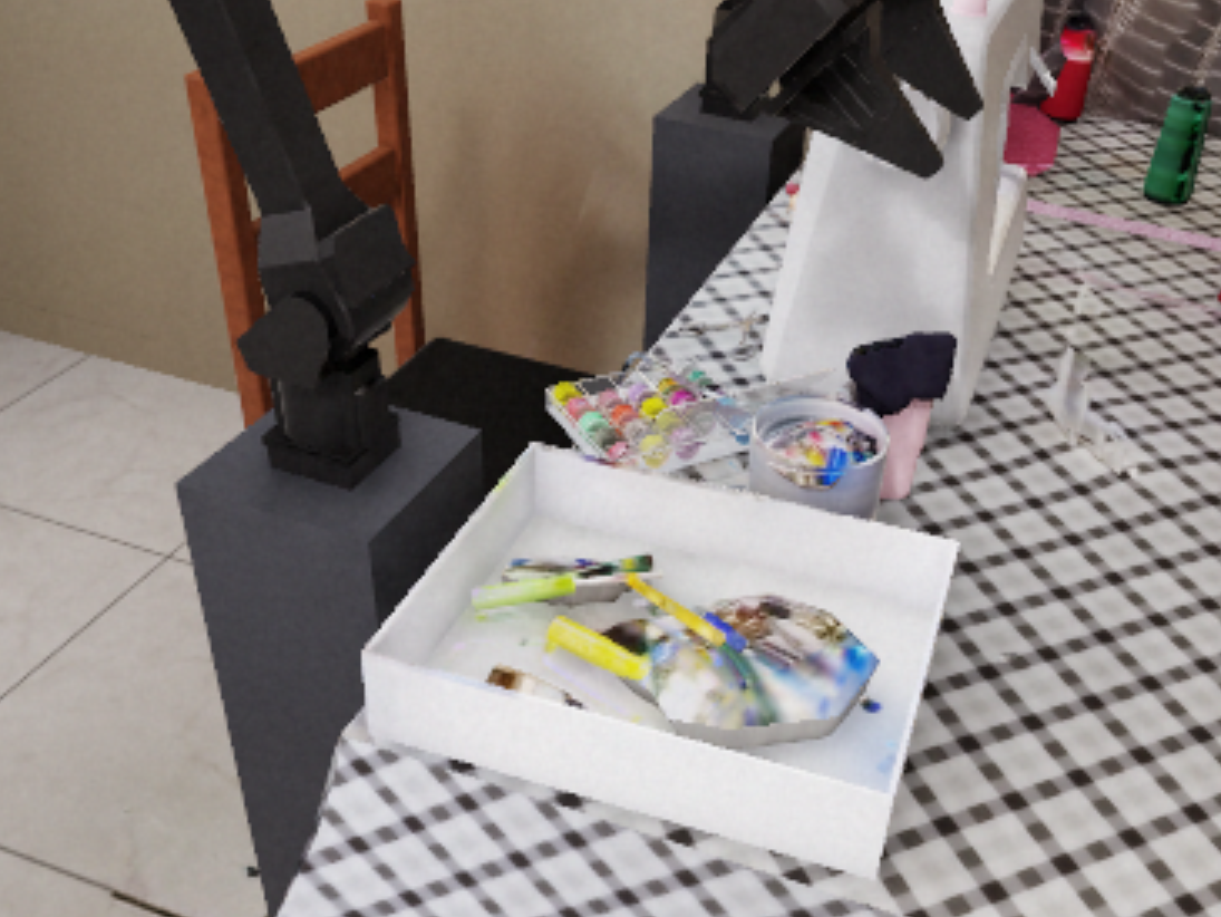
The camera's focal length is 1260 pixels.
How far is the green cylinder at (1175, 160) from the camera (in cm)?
120.9
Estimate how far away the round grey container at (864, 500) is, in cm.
73.4
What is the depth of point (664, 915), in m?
0.629
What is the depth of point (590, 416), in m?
0.857
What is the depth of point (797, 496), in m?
0.732
